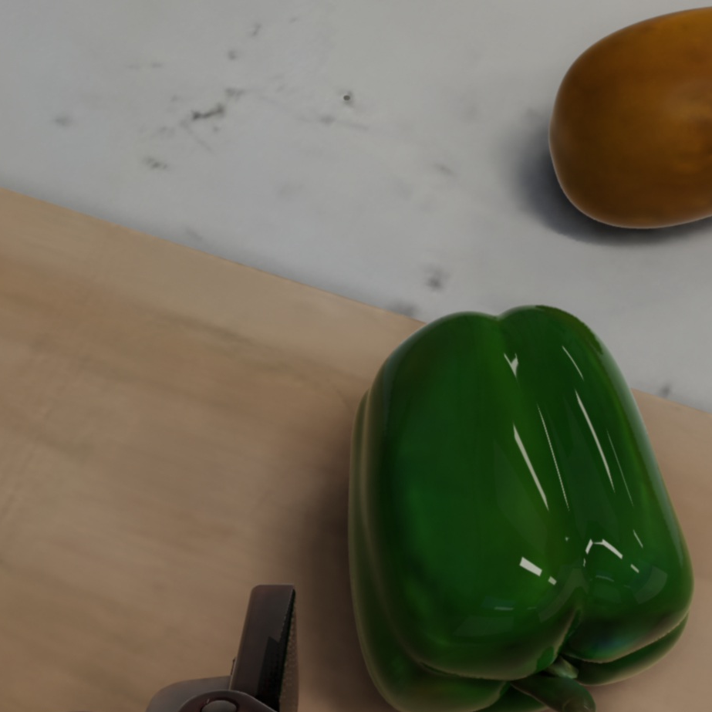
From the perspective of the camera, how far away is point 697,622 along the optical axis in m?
0.276

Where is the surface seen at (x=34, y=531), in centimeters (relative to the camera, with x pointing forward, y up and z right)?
(29.5, -4.5, -8.3)

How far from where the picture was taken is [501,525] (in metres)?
0.218

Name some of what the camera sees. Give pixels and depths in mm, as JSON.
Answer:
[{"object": "green bell pepper", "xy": [561, 490], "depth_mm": 224}]

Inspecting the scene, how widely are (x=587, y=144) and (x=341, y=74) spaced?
0.343 ft

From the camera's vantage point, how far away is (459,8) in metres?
0.412

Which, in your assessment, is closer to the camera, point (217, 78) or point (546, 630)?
point (546, 630)

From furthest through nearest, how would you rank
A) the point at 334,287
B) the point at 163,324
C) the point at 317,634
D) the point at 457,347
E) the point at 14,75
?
the point at 14,75
the point at 334,287
the point at 163,324
the point at 317,634
the point at 457,347

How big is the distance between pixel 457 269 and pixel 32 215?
5.16 inches

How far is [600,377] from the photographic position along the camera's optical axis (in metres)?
0.241

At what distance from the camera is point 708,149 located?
321 mm

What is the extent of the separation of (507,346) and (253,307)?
0.343 ft

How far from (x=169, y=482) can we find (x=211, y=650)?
0.154ft

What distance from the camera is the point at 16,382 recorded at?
31.7cm

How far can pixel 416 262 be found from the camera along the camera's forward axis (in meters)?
0.357

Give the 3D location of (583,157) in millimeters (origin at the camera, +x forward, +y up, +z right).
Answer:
(336, 59, 67)

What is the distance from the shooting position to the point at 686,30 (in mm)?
329
